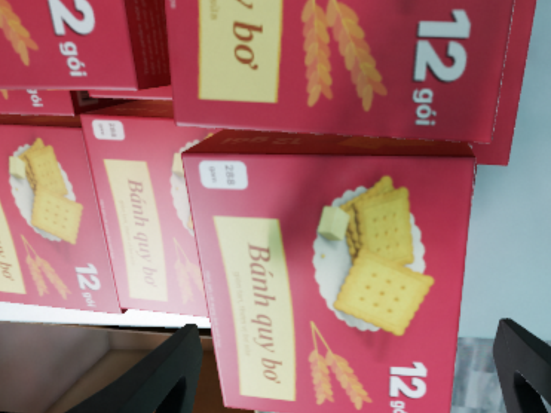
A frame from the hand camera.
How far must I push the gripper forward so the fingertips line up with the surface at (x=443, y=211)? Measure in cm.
about 1.8 cm

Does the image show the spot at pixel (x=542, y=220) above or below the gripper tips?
above

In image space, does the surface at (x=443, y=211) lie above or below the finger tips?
above

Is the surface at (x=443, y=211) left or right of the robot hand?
right

